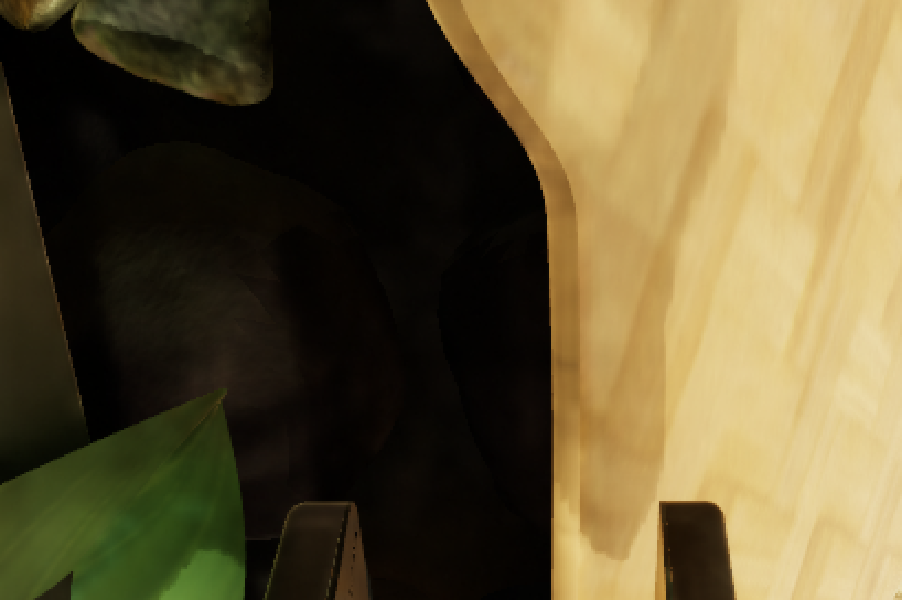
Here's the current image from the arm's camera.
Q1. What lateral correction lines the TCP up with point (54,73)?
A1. 0.119 m left

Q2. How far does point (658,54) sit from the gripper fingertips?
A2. 0.058 m

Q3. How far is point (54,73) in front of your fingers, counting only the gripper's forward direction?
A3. 0.196 m

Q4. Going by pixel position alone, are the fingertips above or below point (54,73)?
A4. below

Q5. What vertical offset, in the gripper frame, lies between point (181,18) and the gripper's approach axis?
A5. 0.027 m up

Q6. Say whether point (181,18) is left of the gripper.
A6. yep

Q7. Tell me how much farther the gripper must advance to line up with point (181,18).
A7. 0.119 m

